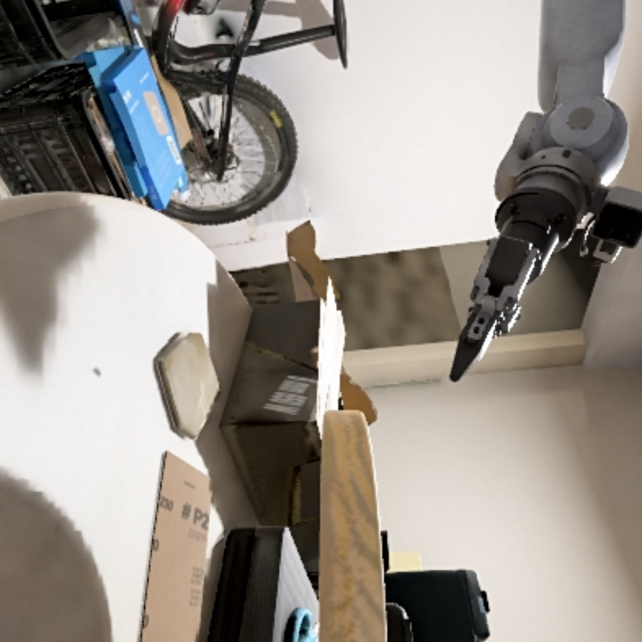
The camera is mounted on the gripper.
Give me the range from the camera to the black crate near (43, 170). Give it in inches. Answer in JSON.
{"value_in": 45.6}
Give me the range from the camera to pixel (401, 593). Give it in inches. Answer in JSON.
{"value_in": 23.9}
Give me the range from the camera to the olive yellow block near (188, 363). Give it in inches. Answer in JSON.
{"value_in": 14.1}
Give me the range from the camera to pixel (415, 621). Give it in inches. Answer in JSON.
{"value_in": 22.7}
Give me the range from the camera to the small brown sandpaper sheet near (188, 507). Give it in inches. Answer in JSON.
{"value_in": 13.1}
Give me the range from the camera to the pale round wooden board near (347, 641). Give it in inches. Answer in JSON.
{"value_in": 4.6}
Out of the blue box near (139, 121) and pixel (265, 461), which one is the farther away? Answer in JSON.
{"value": "blue box near (139, 121)"}
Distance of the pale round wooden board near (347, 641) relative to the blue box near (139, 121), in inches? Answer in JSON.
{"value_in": 52.3}
